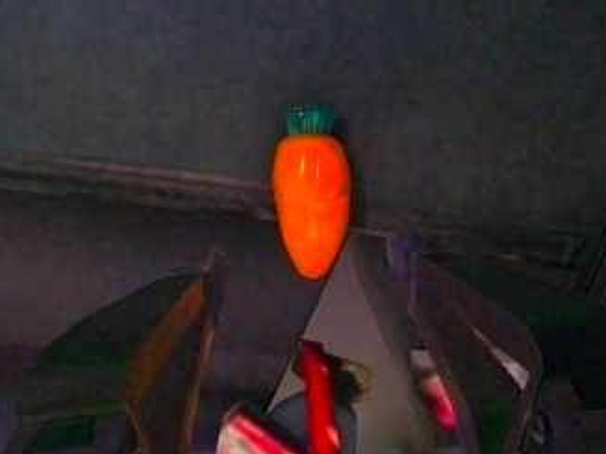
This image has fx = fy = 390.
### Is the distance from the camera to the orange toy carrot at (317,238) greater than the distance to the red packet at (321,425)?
Nope.

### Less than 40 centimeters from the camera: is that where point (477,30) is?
Yep.

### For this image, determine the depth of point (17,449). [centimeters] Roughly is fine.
7 centimeters.

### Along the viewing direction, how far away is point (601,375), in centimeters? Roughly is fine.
8 centimeters.

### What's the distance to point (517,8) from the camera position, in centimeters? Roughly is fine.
18 centimeters.

